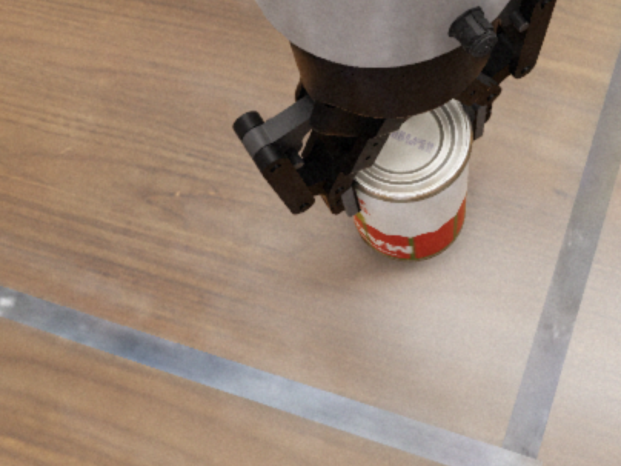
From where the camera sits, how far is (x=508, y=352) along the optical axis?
0.446 meters

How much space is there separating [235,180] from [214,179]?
0.014 m

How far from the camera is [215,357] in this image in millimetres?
468

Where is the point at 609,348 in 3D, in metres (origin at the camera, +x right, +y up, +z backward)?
(0.164, -0.063, -0.440)

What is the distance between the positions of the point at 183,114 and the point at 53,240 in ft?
0.374

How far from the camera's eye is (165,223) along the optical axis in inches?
19.71

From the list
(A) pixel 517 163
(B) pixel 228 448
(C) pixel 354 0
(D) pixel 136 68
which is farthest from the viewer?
(D) pixel 136 68

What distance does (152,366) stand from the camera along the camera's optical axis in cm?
47.1

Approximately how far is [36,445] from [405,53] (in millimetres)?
344

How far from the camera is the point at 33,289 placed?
0.498 meters

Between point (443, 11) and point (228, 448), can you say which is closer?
point (443, 11)

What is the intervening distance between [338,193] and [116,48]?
0.259m

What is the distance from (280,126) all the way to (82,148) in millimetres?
255

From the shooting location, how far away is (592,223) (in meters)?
0.464

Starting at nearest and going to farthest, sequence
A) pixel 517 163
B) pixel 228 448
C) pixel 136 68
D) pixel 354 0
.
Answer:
pixel 354 0, pixel 228 448, pixel 517 163, pixel 136 68

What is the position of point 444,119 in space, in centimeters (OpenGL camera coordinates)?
(6.4, 5.4, -38.4)

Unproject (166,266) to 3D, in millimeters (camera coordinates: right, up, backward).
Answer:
(-87, -20, -491)

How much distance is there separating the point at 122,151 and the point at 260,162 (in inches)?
9.34

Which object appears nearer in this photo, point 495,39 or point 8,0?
point 495,39

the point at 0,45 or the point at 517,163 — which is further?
the point at 0,45

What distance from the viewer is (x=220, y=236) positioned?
493 millimetres

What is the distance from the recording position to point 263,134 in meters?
0.311

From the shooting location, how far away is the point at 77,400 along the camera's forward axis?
1.543 feet
